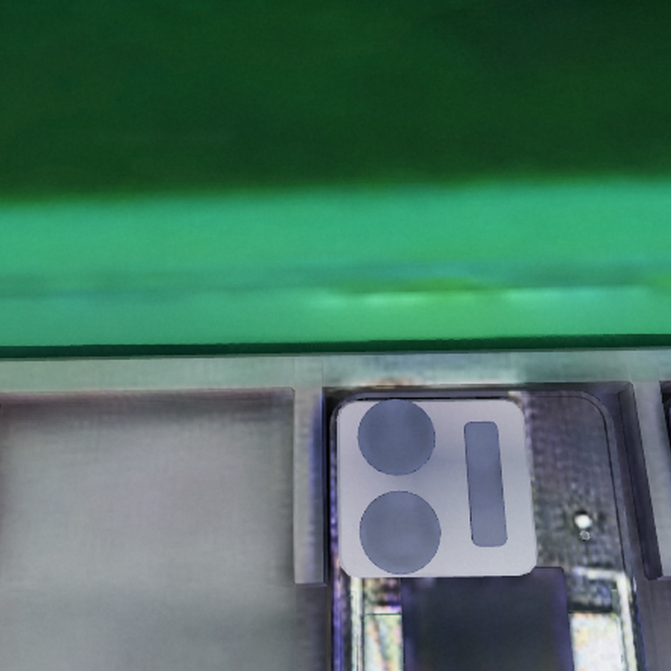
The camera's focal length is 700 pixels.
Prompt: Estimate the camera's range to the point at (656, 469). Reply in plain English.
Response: The range from the camera to the point at (656, 469) is 18.4cm.

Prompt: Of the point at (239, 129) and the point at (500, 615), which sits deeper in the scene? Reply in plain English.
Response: Comparing how far the point at (239, 129) and the point at (500, 615) are from the camera, the farther is the point at (239, 129).

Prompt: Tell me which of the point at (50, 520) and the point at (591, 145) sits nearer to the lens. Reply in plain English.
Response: For the point at (50, 520) versus the point at (591, 145), closer to the camera is the point at (50, 520).

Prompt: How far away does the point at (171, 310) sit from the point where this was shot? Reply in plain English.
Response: The point at (171, 310) sits 23.3cm from the camera.

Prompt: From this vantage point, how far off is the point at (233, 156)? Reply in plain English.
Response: The range from the camera to the point at (233, 156) is 25.3cm.

